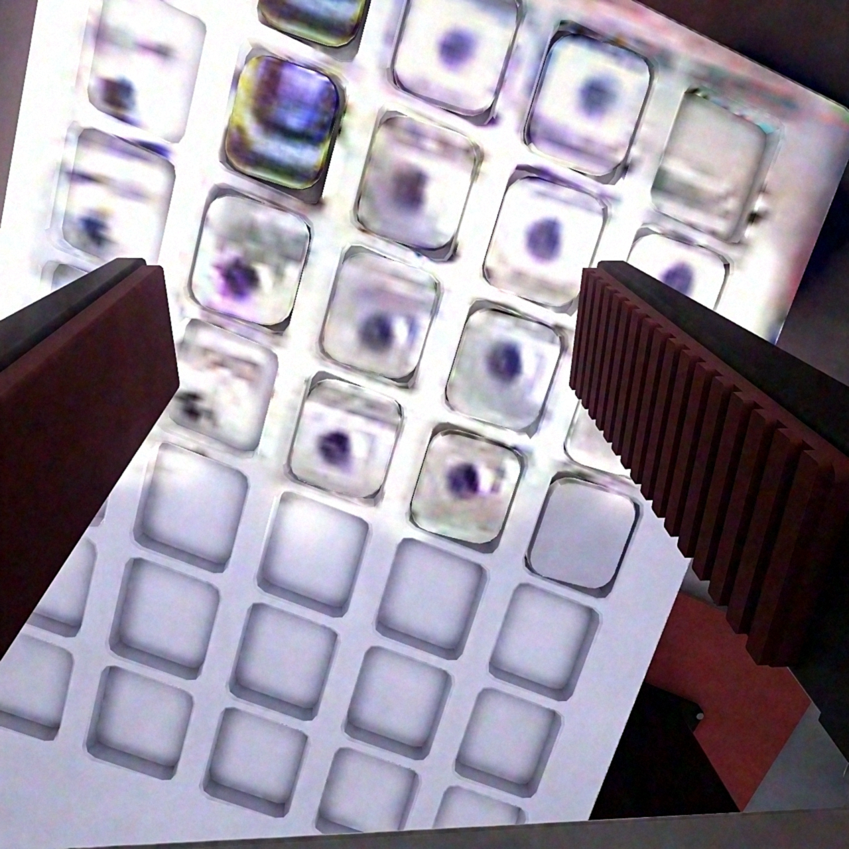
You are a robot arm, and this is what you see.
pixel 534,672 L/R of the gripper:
right
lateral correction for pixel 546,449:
right
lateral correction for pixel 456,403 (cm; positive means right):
3.5
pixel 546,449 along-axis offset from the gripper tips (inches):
6.5
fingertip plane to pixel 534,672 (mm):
146
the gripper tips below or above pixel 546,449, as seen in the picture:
above
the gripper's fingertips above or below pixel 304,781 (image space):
above
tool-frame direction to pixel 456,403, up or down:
down
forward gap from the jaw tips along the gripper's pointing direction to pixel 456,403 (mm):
171
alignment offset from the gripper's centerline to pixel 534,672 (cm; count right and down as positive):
(7.6, 23.8)
